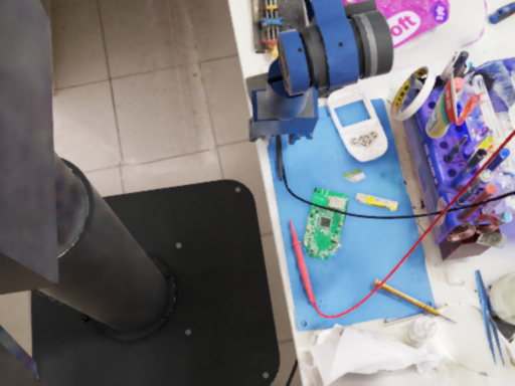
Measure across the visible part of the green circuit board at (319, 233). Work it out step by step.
Actual span ~ 5.5 cm
Edges: (304, 230), (340, 238)
Span in pixels = sqrt((340 - 304)**2 + (238 - 230)**2) = 37 px
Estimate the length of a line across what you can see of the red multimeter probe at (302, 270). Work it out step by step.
Actual span ~ 12.4 cm
Edges: (290, 220), (310, 301)
Span in pixels = sqrt((310 - 290)**2 + (301 - 220)**2) = 83 px
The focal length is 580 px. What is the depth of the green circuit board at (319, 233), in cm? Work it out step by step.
Depth = focal length * actual span / span in pixels = 580 * 5.5 / 37 = 86.2 cm
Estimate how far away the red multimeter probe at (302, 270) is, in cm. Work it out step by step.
Depth = focal length * actual span / span in pixels = 580 * 12.4 / 83 = 86.7 cm
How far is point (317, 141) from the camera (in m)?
0.928
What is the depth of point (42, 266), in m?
0.483
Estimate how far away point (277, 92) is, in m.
0.612
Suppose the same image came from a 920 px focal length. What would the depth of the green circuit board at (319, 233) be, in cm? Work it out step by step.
Depth = focal length * actual span / span in pixels = 920 * 5.5 / 37 = 136.8 cm
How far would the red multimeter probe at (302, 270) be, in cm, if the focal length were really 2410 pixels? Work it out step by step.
Depth = focal length * actual span / span in pixels = 2410 * 12.4 / 83 = 360.0 cm
